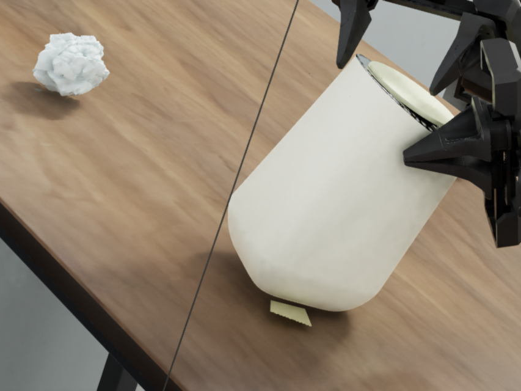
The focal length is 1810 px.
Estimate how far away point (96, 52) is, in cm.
183.9
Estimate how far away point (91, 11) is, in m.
2.111
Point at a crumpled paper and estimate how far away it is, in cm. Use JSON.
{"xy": [58, 72], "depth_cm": 183.0}
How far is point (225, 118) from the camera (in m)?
1.957
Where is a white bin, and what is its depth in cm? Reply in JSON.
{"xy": [324, 228], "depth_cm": 157.0}
